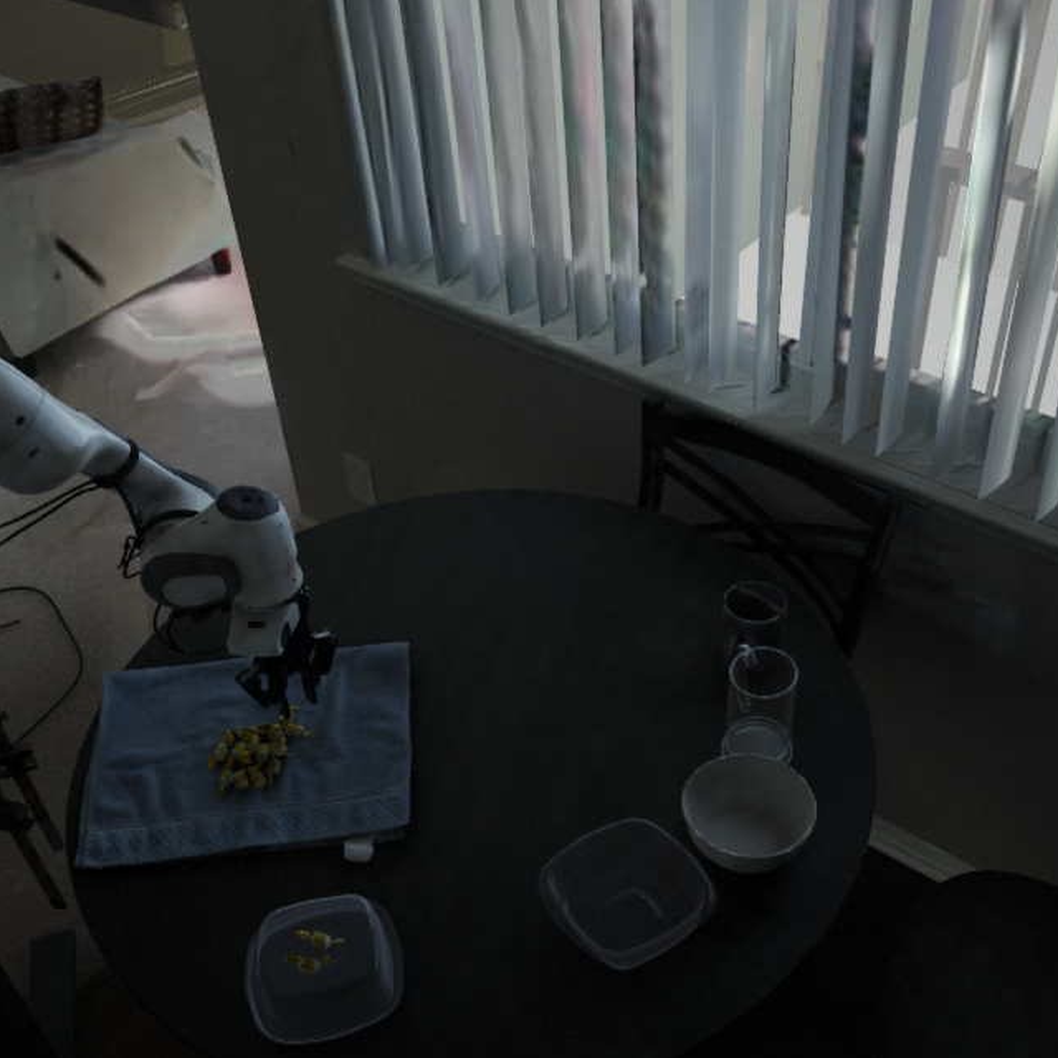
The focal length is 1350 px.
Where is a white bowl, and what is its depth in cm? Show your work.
Location: (756, 820)
Endpoints: (683, 813), (816, 813)
Apparent size = 816 - 683 = 133 px
Physical size: about 16.0 cm
Depth = focal length * physical size / apparent size = 1350 * 16.0 / 133 = 162.4 cm
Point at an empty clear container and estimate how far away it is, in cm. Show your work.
Location: (614, 903)
Endpoints: (567, 935), (685, 846)
Apparent size = sqrt((685 - 567)^2 + (935 - 846)^2) = 148 px
Physical size: about 18.0 cm
Depth = focal length * physical size / apparent size = 1350 * 18.0 / 148 = 164.2 cm
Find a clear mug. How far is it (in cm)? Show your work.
Location: (766, 676)
Endpoints: (727, 699), (793, 707)
Apparent size = sqrt((793 - 727)^2 + (707 - 699)^2) = 66 px
Physical size: about 8.2 cm
Depth = focal length * physical size / apparent size = 1350 * 8.2 / 66 = 167.7 cm
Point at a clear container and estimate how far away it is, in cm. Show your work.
Location: (293, 1012)
Endpoints: (244, 985), (402, 953)
Apparent size = sqrt((402 - 244)^2 + (985 - 953)^2) = 161 px
Physical size: about 18.1 cm
Depth = focal length * physical size / apparent size = 1350 * 18.1 / 161 = 151.8 cm
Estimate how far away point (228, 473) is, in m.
3.470
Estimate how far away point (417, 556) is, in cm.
209.7
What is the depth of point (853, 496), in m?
2.018
